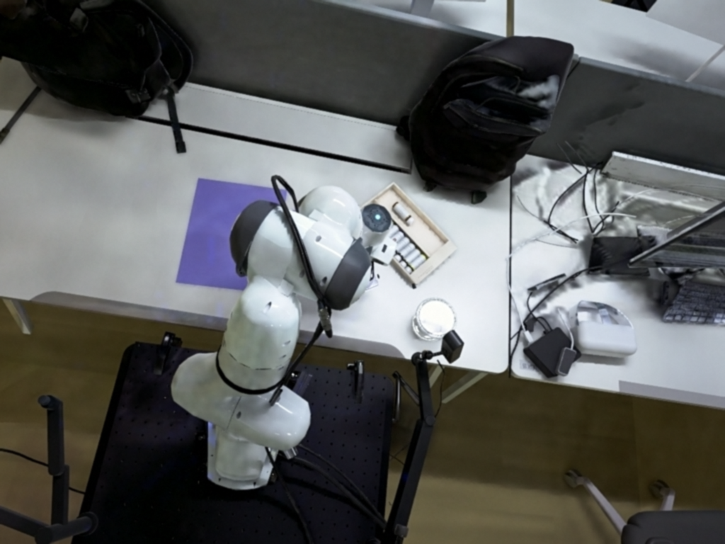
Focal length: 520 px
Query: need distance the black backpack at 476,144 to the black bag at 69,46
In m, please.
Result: The black backpack at 476,144 and the black bag at 69,46 sit about 1.10m from each other.
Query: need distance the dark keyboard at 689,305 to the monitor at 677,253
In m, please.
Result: The dark keyboard at 689,305 and the monitor at 677,253 sit about 0.27m from each other.
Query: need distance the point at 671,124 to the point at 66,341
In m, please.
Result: The point at 671,124 and the point at 66,341 sit about 2.22m from each other.
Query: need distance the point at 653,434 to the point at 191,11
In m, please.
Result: The point at 653,434 and the point at 191,11 sit about 2.39m from each other.
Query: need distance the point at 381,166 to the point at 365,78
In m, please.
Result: The point at 381,166 and the point at 365,78 sit about 0.32m from each other.
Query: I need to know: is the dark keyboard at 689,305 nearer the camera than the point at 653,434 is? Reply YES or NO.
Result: YES.
